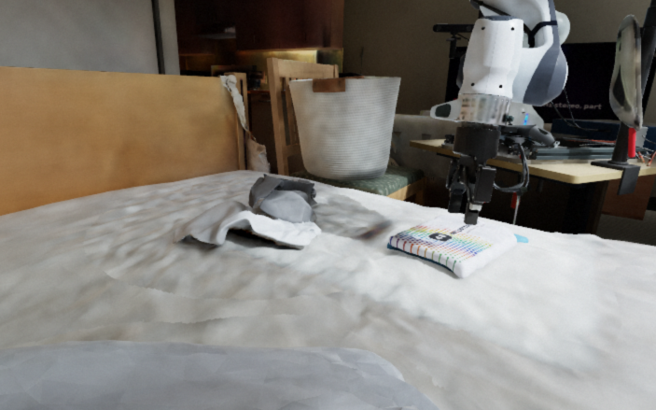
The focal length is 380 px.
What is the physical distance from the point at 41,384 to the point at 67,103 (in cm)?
101.2

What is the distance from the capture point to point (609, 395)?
43.0cm

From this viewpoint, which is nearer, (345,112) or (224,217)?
(224,217)

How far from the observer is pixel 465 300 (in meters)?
0.621

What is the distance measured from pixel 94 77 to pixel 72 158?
235mm

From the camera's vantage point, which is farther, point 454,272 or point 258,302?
point 454,272

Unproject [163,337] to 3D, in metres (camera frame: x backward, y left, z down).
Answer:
(-0.486, 0.210, 0.169)

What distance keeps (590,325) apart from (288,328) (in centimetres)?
43.7

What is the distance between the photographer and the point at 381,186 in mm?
1334

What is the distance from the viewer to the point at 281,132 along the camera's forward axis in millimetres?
1472

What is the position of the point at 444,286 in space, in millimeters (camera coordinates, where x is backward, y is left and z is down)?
(-648, -199, 139)

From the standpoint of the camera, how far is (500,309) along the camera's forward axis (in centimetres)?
59.3

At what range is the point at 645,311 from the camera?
0.589 m

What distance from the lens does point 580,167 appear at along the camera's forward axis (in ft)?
3.657

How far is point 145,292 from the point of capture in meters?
0.593

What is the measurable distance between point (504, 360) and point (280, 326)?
290 millimetres
